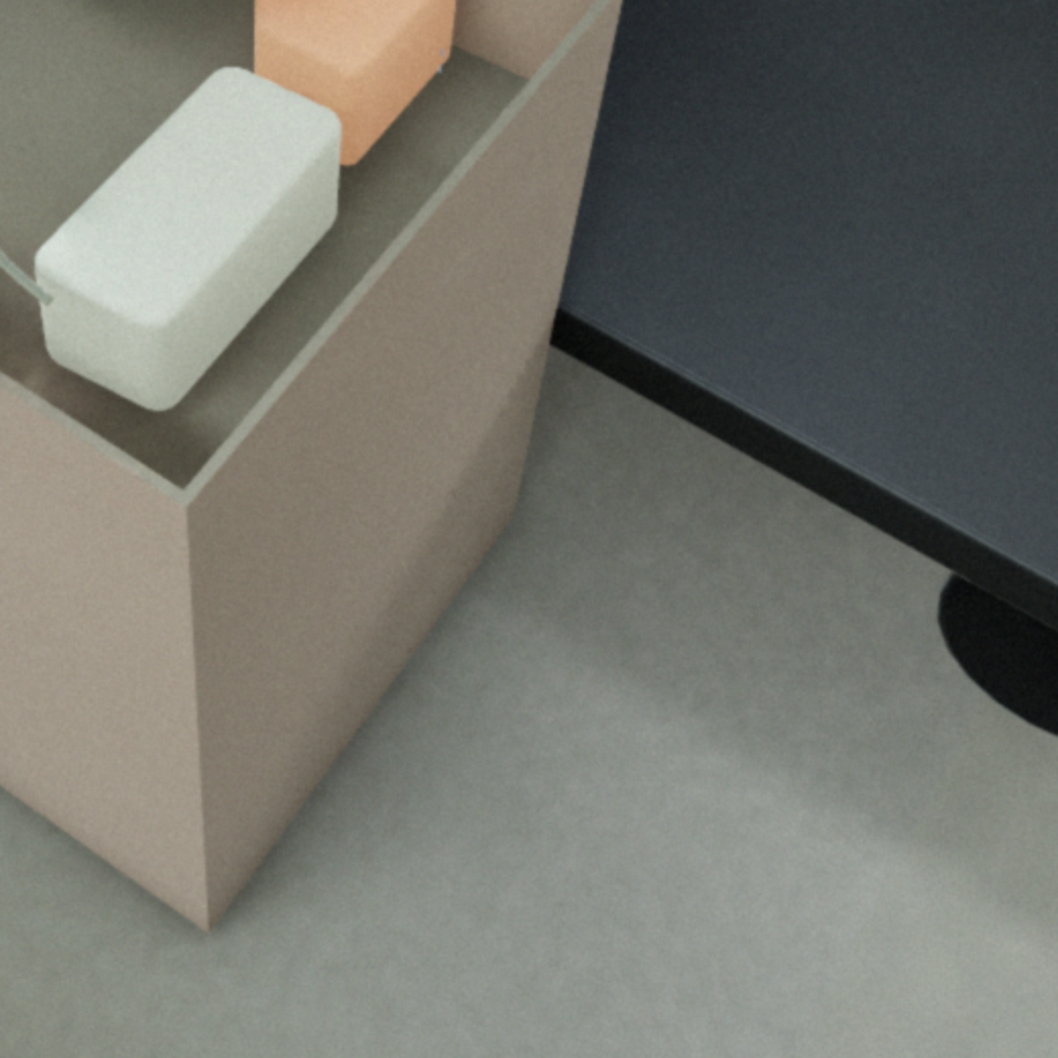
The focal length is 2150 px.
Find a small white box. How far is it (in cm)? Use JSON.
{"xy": [114, 296], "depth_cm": 62.0}
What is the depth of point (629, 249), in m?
0.86
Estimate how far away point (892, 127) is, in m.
0.91
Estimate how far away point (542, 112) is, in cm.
68.2
